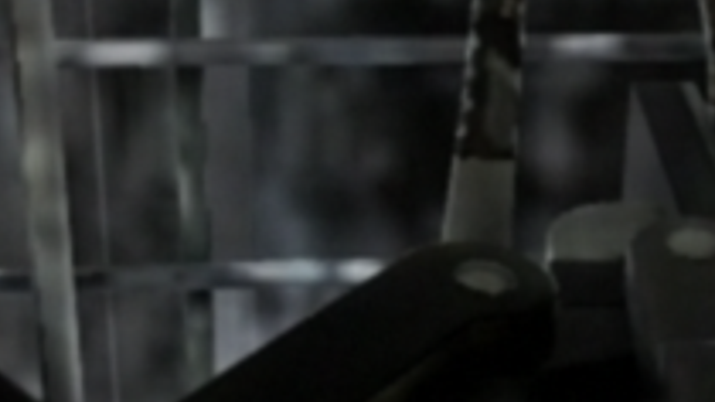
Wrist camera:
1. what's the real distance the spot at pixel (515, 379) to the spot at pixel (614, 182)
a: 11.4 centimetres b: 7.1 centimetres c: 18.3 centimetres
a: 11.4 centimetres
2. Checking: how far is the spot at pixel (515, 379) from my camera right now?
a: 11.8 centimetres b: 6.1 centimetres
a: 11.8 centimetres
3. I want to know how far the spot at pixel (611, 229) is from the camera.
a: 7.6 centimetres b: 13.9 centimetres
b: 13.9 centimetres
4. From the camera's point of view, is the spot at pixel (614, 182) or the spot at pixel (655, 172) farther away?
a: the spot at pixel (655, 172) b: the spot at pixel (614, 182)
b: the spot at pixel (614, 182)
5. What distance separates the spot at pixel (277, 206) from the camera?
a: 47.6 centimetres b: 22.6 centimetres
b: 22.6 centimetres
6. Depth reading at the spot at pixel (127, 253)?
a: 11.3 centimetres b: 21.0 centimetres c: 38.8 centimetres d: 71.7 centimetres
b: 21.0 centimetres
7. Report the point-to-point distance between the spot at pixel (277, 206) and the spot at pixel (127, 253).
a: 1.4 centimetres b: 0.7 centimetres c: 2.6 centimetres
c: 2.6 centimetres
